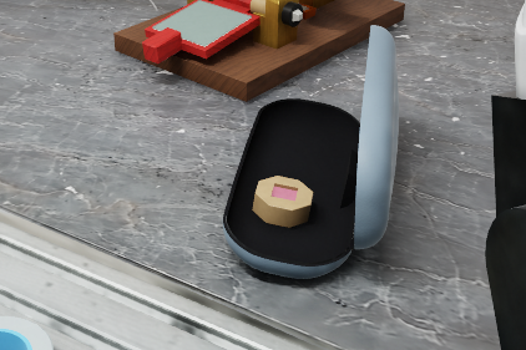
(1) How broad is the tan octagonal block? A rough figure will do.
Solution: Roughly 0.03 m.
(2) For the tape roll and the mirror at column 211, row 21, which is farther from the camera?
Solution: The mirror.
(3) I want to know how far the tan octagonal block is from the camera. A rough figure will do.
Solution: Roughly 0.43 m.
